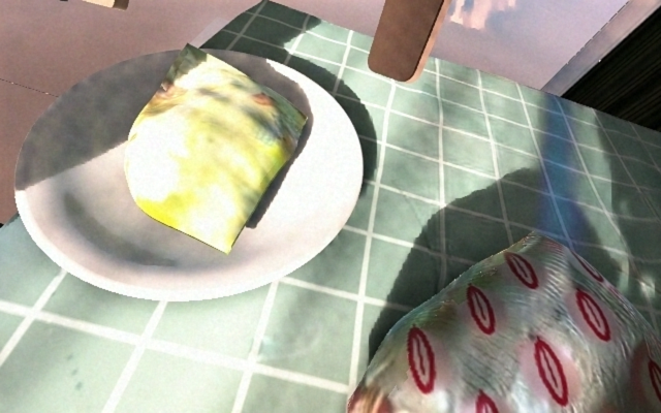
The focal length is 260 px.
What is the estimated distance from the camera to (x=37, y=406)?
0.096m

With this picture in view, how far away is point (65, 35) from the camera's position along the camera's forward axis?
43.76 inches

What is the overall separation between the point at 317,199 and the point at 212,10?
1.763 meters

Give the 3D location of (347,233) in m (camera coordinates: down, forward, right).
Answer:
(0.017, 0.157, 0.010)

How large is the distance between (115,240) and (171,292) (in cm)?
4.1

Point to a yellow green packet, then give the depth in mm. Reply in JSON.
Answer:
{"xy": [177, 147], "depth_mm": 131}

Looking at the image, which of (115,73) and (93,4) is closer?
(115,73)

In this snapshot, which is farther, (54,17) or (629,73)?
(54,17)

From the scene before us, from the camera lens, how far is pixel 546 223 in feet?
0.619

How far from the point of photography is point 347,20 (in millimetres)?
1647

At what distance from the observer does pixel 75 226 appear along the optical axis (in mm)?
121

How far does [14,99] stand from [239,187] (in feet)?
4.497

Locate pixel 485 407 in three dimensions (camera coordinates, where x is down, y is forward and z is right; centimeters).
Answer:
(6.8, 8.8, 5.3)

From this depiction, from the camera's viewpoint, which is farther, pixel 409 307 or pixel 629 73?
pixel 629 73

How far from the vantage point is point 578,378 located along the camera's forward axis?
0.096 meters

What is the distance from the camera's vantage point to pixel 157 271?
0.118 metres

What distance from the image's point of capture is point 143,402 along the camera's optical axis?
0.102m

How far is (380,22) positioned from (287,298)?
0.422 feet
